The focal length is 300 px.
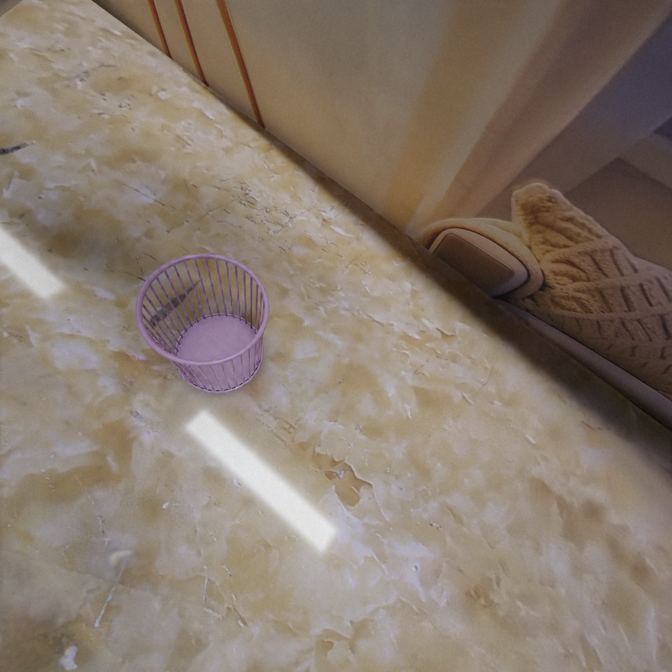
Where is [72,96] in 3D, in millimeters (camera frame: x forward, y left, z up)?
(342, 296, 269)

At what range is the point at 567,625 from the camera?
0.903 feet

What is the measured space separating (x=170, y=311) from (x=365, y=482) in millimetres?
239

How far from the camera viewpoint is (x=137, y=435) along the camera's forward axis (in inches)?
9.64

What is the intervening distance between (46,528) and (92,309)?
0.168 metres

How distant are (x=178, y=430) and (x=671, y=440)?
571 mm

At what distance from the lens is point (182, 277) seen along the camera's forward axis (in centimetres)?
30.0

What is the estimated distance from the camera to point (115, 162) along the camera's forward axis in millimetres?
326

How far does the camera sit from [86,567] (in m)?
0.211

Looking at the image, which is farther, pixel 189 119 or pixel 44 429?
pixel 189 119

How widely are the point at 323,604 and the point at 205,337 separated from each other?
0.239 meters

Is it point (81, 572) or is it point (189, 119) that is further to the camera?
point (189, 119)

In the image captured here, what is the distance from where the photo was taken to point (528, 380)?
1.183 ft

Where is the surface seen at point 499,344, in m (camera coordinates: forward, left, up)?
(0.369, -0.198, -0.010)

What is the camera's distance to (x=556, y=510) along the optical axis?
312 mm

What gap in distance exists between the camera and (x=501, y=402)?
34.1 cm

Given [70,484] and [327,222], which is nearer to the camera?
[70,484]
